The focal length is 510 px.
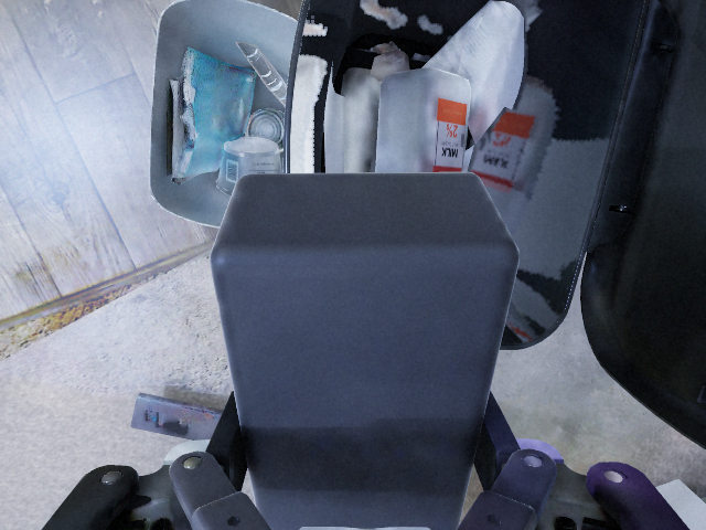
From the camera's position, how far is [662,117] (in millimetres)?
409

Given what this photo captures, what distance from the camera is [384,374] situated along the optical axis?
0.14 m

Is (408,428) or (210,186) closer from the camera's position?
(408,428)

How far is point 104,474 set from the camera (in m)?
0.13

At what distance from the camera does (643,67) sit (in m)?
0.40

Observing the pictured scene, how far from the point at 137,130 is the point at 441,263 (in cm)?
95.0

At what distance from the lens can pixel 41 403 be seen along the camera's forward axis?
3.408ft

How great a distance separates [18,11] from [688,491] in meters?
1.65

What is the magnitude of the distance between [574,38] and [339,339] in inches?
18.46

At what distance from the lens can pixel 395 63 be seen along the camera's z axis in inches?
30.29

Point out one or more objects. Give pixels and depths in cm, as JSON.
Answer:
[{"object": "light blue wrapper", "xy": [191, 149], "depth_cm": 73.2}, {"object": "clear plastic trash", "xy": [258, 62], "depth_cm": 80.4}, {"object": "dark rectangular block", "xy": [357, 289], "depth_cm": 12.4}]

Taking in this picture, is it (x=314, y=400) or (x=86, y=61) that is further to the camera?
(x=86, y=61)

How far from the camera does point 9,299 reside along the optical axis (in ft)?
3.25

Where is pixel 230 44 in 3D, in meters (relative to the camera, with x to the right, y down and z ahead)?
(-0.192, -0.343, 0.800)

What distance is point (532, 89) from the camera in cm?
55.2

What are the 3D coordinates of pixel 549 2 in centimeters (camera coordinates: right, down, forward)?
(20.5, -27.3, 53.6)

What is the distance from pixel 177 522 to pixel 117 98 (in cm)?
95.2
